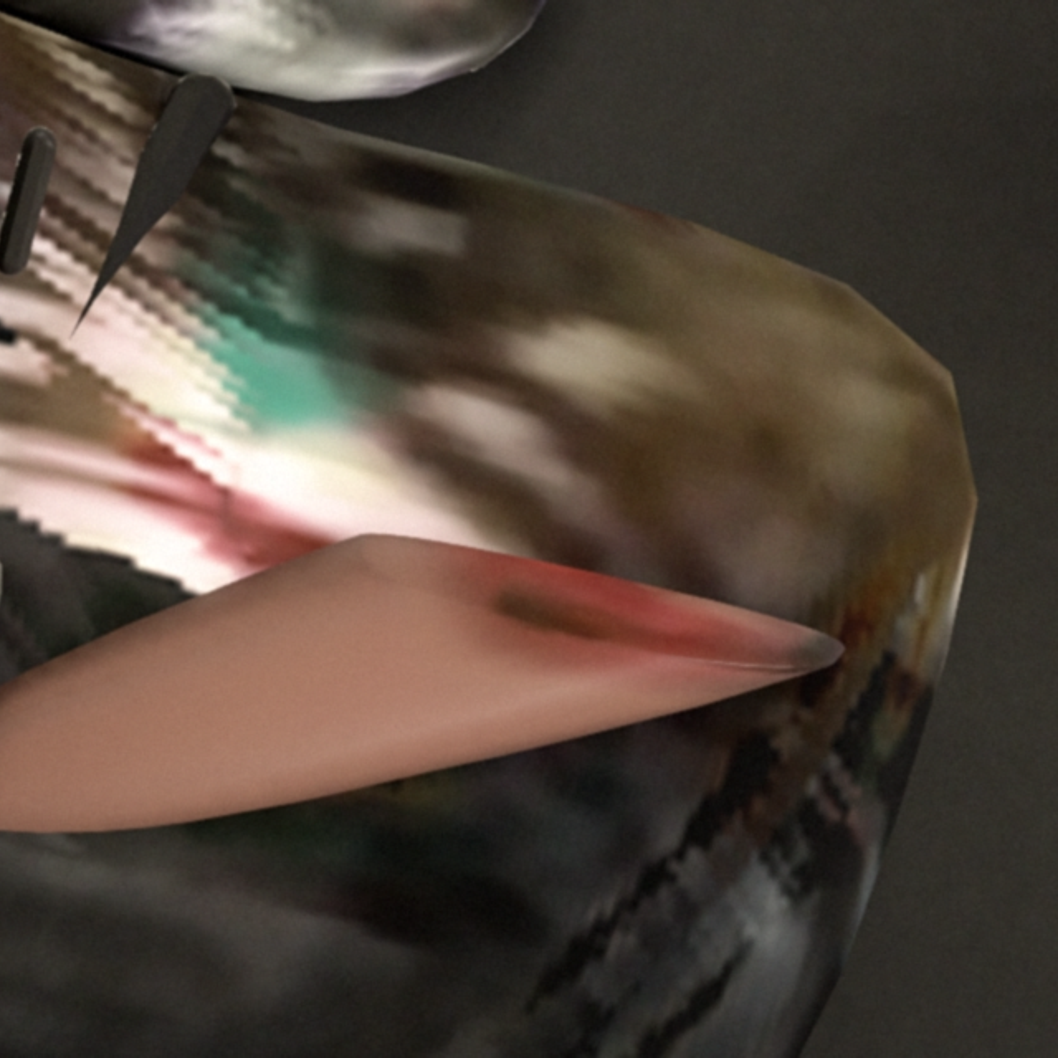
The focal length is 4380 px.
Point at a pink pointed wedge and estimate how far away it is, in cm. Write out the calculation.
Position in the image: (372, 645)
Opposite edges: (345, 539), (400, 778)
Apparent size = √((400 - 345)² + (778 - 539)²) = 245 px
True size ≈ 2.3 cm
Distance = focal length · true size / apparent size = 4380 · 2.3 / 245 = 41.1 cm
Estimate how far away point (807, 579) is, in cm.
40.9
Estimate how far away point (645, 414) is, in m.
0.410
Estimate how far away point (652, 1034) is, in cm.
38.7
